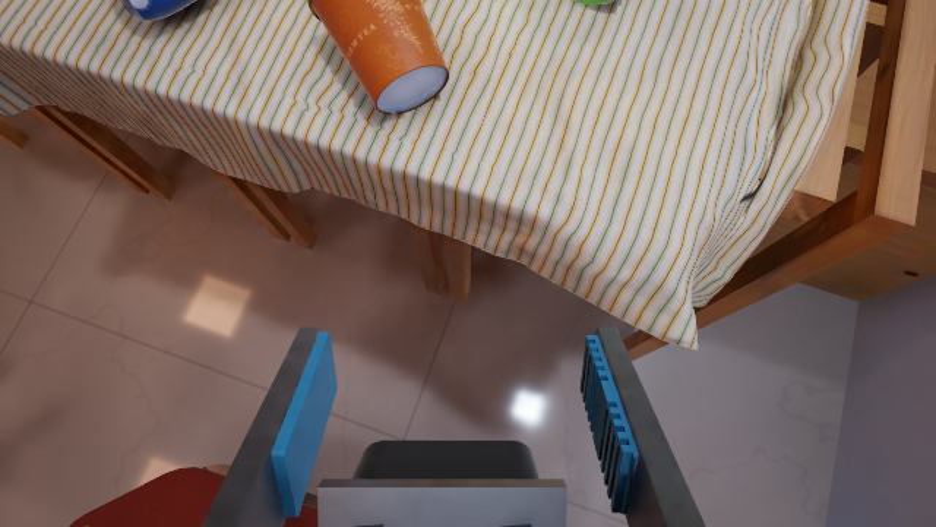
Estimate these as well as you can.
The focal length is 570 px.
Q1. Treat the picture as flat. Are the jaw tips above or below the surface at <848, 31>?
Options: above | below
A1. below

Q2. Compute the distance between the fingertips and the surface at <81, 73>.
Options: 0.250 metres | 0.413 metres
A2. 0.413 metres

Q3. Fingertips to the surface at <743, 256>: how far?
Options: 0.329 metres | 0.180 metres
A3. 0.329 metres

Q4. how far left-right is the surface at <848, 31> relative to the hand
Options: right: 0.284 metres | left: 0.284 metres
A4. right: 0.284 metres

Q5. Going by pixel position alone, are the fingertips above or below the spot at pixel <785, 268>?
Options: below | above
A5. below

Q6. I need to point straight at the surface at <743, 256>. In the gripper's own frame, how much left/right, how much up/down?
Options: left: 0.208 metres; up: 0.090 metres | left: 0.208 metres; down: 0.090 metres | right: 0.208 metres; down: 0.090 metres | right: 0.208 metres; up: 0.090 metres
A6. right: 0.208 metres; down: 0.090 metres

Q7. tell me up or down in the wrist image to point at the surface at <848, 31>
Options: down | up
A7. up

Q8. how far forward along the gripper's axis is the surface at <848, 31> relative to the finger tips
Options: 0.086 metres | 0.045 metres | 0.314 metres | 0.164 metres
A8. 0.314 metres

